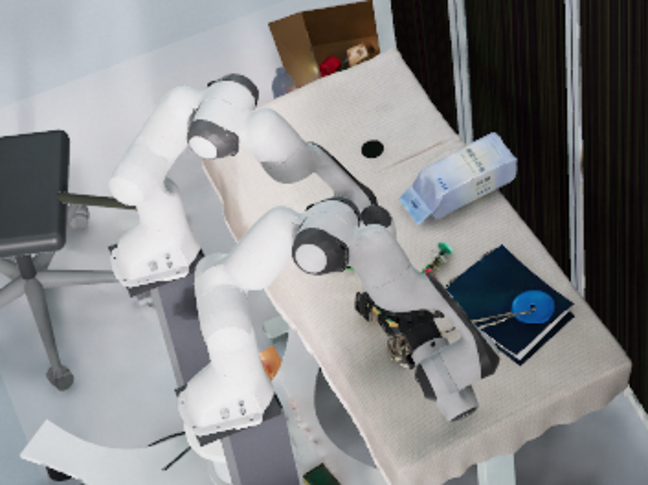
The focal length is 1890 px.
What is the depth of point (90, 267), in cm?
575.0
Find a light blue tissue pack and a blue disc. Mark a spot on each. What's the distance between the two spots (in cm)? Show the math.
Light blue tissue pack: pixel (459, 175), depth ≈ 468.1 cm
Blue disc: pixel (535, 300), depth ≈ 445.8 cm
Offset across the image ≈ 33.7 cm
Depth offset = 468.1 - 445.8 = 22.3 cm
Distance = sqrt(offset across the image^2 + depth offset^2) = sqrt(33.7^2 + 22.3^2) = 40.4 cm
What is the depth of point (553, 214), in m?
5.141
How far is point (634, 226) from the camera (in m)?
4.564
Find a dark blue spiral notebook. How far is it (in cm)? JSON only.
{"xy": [485, 280], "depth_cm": 454.0}
